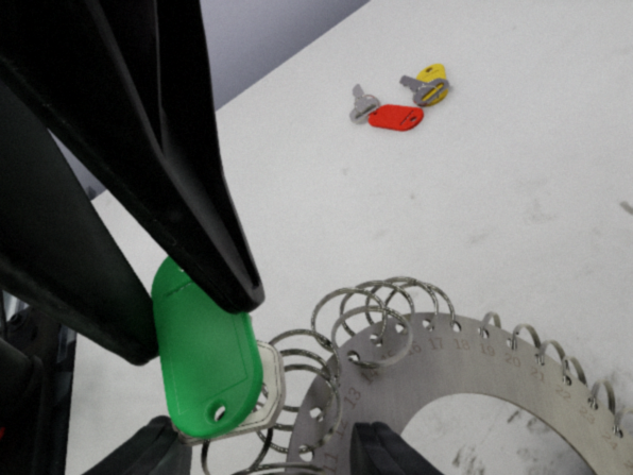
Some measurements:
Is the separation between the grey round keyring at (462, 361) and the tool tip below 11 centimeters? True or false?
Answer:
true
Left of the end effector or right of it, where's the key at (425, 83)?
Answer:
Aligning the TCP with the key at (425, 83) requires a shift to the right.
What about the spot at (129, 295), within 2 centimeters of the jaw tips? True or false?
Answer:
false
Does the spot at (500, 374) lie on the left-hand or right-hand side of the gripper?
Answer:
To bring the tool in line with the spot at (500, 374), nudge it right.
